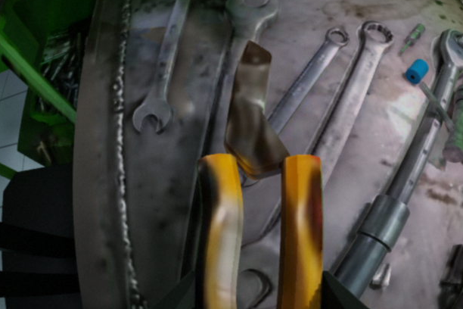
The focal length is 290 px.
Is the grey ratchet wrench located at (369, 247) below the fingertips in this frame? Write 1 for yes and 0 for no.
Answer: 0.
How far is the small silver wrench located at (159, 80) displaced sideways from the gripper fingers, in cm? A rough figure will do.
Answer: 9 centimetres to the left or so.
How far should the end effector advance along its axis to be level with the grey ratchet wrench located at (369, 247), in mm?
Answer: Roughly 53 millimetres ahead of the tips.
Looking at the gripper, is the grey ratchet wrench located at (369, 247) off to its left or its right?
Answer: Going by the photo, right.
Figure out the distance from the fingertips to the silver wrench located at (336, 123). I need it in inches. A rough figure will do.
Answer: It measures 6 inches.
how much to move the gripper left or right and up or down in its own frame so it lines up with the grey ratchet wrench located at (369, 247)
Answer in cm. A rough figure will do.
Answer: Aligning the claw with the grey ratchet wrench located at (369, 247) in gripper coordinates takes 7 centimetres to the right and 3 centimetres down.
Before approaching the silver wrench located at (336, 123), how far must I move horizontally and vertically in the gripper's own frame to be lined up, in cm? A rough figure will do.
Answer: The gripper should go 6 centimetres to the right and 3 centimetres up.
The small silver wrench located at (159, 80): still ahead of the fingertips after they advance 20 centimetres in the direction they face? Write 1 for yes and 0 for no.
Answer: 0
